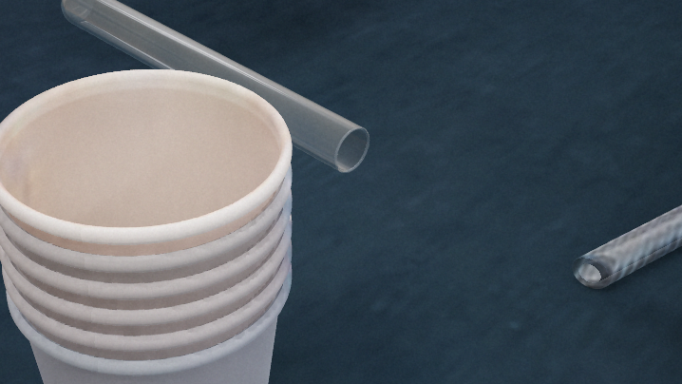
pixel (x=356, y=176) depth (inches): 19.8
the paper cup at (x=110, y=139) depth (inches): 12.8
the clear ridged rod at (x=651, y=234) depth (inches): 17.8
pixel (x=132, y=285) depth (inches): 10.6
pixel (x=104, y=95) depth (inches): 12.6
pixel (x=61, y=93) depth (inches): 12.3
